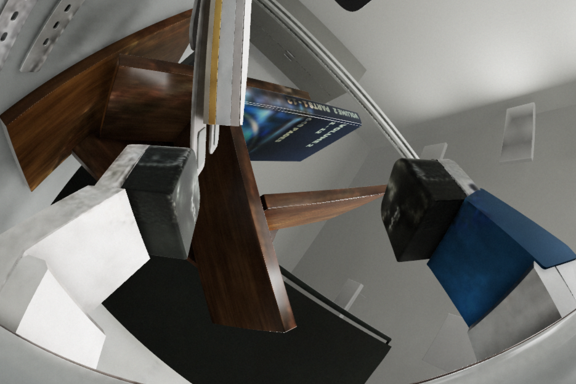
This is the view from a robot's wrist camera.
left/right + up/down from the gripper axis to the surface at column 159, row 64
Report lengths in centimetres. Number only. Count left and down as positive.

[+11.1, +1.6]

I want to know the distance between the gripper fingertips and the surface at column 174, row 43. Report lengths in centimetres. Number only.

34.6

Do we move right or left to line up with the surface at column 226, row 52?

left

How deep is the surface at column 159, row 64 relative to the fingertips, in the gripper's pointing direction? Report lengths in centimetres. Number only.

19.7

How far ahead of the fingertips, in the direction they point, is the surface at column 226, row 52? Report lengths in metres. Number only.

0.037

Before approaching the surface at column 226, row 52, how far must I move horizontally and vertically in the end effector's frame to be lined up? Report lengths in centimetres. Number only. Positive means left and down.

[+2.0, -2.1]

